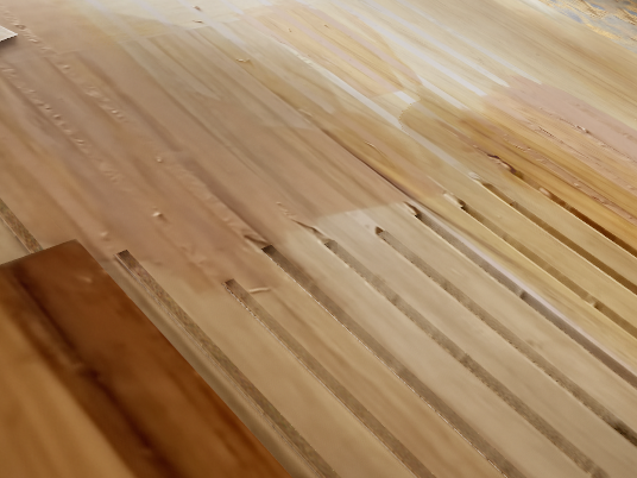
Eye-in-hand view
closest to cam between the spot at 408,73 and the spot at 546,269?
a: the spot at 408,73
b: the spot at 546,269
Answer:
b
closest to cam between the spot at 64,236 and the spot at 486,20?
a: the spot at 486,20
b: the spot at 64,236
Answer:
b
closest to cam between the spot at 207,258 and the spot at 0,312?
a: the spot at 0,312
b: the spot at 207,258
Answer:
a
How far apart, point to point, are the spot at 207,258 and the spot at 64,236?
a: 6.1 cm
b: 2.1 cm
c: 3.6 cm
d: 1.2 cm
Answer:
a
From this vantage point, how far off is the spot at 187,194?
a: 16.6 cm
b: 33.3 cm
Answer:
b
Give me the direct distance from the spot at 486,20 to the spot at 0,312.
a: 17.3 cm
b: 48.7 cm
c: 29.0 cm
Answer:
b
